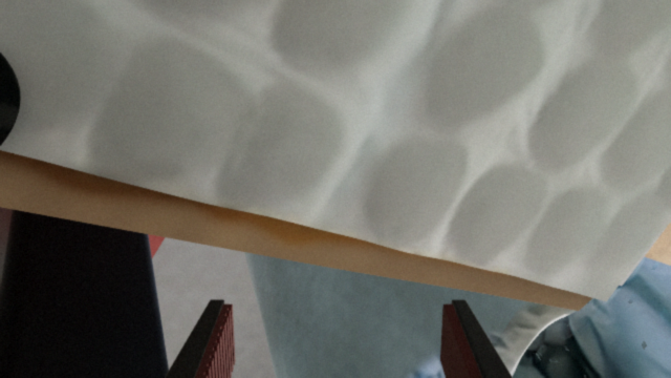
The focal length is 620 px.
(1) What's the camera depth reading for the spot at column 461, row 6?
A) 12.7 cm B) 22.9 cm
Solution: B
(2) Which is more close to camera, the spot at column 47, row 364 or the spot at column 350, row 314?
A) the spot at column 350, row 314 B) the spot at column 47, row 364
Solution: B
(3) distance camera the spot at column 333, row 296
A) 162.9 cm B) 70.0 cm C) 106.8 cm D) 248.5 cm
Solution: B
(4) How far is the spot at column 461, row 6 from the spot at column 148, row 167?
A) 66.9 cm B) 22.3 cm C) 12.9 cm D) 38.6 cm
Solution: C
